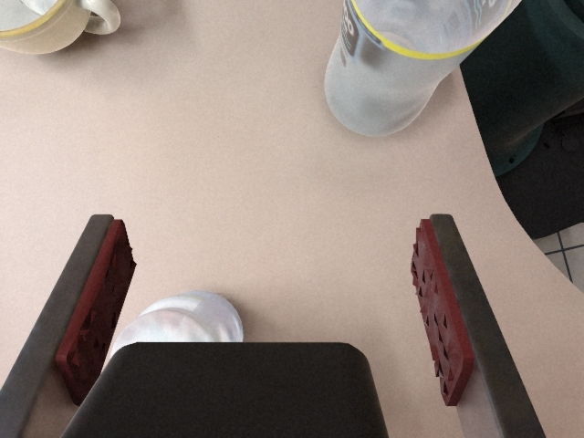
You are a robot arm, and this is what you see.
In this image, the spot at pixel (x=496, y=56) is behind the spot at pixel (x=440, y=273) by roughly 0.439 meters.
In this image, the spot at pixel (x=536, y=36) is behind the spot at pixel (x=203, y=410) by roughly 0.440 meters.
In this image, the spot at pixel (x=552, y=261) is behind the spot at pixel (x=396, y=60) by roughly 0.870 meters.
distance from the spot at pixel (x=396, y=60) to the spot at pixel (x=552, y=261) is roughly 1.021 meters
From where the picture was taken, the spot at pixel (x=73, y=309) is about 0.100 meters away.
The Euclidean distance from the spot at pixel (x=440, y=273) to the spot at pixel (x=496, y=56) measures 0.512 meters.
